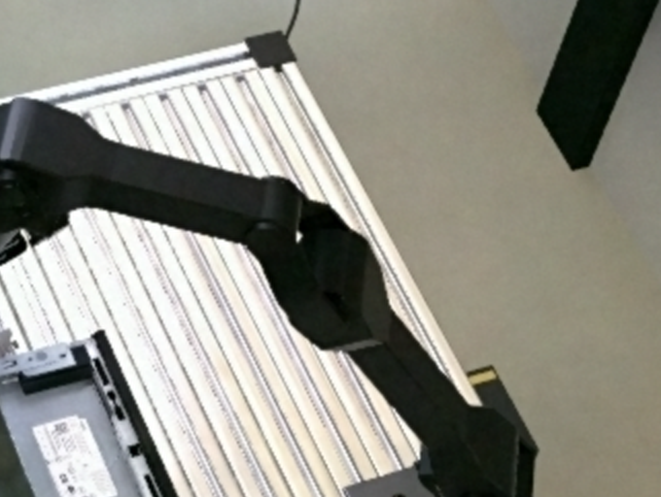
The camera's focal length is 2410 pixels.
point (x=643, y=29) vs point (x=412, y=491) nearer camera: point (x=412, y=491)
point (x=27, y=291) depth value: 2.2 m
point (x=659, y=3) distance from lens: 3.1 m
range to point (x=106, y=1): 3.4 m
